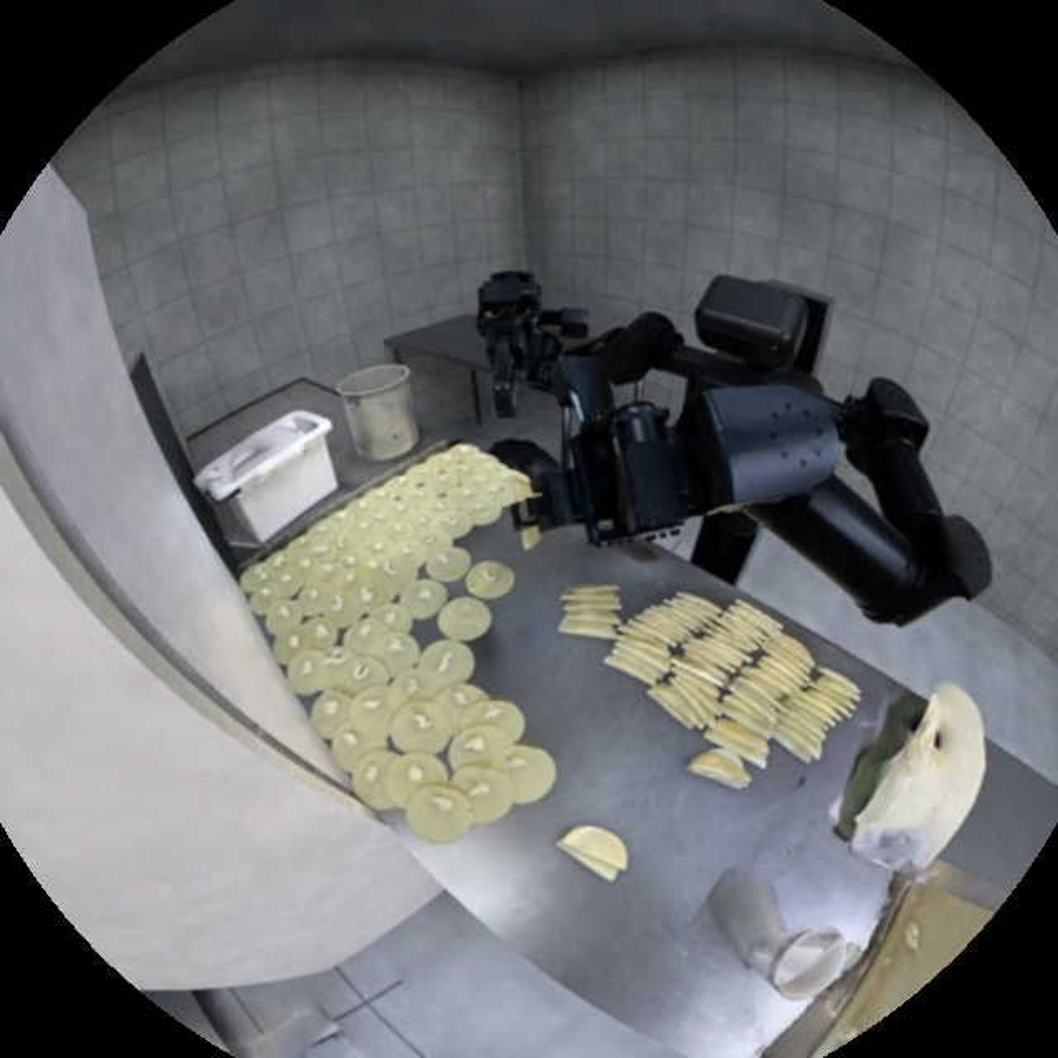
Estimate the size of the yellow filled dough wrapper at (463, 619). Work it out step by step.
Physical size ≈ 8.9 cm
Endpoints: (438, 619), (490, 619)
Size in pixels = 490 − 438 = 52 px
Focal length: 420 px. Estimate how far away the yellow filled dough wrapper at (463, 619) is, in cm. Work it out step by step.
Depth = focal length × physical size / size in pixels = 420 × 8.9 / 52 = 71.9 cm
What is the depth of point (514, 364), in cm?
58.6
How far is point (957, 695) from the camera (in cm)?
38.5
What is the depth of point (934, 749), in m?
0.333
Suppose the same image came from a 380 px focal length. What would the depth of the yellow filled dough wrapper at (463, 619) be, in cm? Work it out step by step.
Depth = focal length × physical size / size in pixels = 380 × 8.9 / 52 = 65.0 cm
